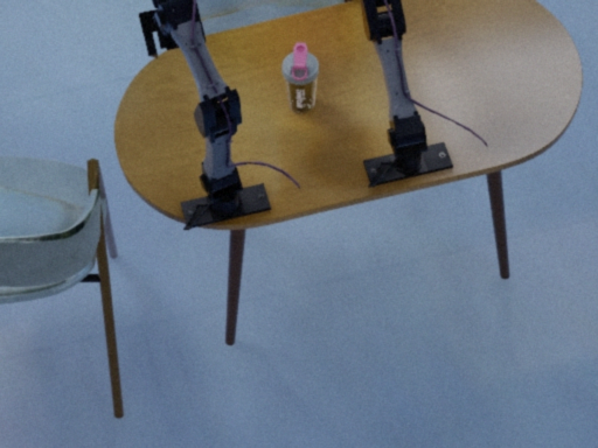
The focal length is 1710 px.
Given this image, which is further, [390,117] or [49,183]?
[49,183]

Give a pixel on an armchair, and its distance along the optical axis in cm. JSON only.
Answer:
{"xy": [60, 204], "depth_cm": 436.9}

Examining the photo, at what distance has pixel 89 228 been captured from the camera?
4112 mm

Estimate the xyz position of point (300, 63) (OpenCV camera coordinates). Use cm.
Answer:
(0.4, -38.9, 413.3)

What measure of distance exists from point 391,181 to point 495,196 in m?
0.44

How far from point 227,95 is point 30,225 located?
2.774 feet

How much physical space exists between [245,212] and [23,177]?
0.66 m

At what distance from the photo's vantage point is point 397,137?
13.387 feet

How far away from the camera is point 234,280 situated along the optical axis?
4.49 m

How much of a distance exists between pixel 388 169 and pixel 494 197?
18.51 inches

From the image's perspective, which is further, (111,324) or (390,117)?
(111,324)

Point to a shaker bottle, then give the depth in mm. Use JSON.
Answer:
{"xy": [297, 99], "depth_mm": 4224}

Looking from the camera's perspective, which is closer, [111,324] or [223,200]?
[223,200]

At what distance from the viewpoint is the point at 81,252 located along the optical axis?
13.511 feet

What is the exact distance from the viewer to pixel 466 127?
4.10 metres

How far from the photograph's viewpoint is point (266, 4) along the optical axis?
4703 millimetres

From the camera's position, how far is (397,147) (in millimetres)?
4128

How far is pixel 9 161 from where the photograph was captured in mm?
4449

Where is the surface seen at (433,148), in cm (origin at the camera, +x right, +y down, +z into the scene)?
(33.3, -18.6, 421.1)
